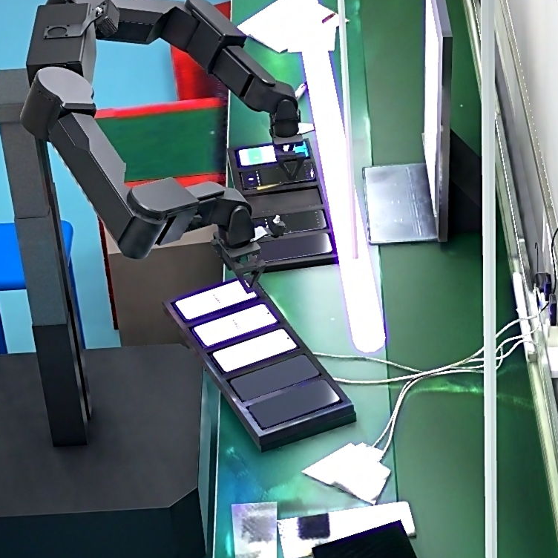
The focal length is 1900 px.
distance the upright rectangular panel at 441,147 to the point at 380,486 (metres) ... 0.8
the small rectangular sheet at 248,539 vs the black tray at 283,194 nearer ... small rectangular sheet
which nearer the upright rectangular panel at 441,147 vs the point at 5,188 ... upright rectangular panel at 441,147
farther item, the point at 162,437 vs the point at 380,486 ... point at 162,437
